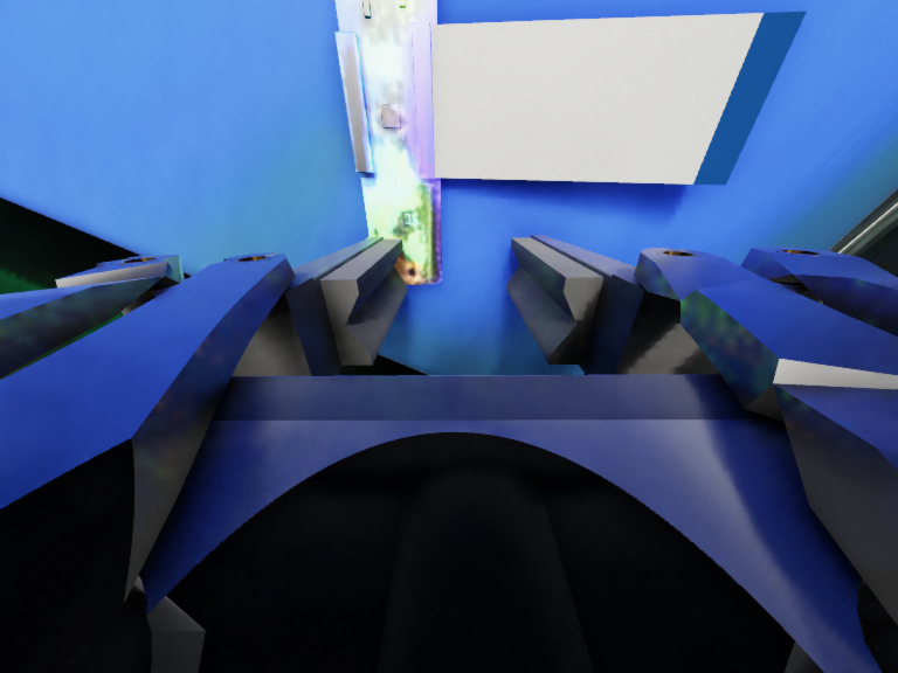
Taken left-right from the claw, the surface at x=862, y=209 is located 16.0cm right.
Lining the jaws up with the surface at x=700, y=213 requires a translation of 9.6cm right and 1.9cm up.
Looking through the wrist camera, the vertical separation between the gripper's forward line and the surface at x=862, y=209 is 2.0cm up.
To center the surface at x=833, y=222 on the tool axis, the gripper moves 15.1cm right and 1.6cm up.
